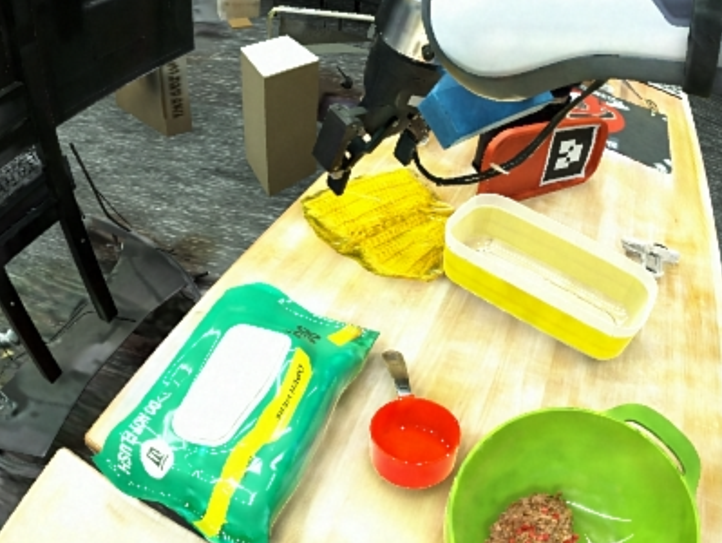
Q1. Would you say the yellow container at pixel (617, 297) lies more than 100 centimeters from where the camera is? (Y/N)
A1. N

Q2. Does the spot at pixel (201, 263) or the red measuring cup at pixel (404, 428) sit farther from the camera?
A2. the spot at pixel (201, 263)

Q3. The spot at pixel (475, 0) from the spot at pixel (89, 306), distance?
A3. approx. 157.5 centimeters

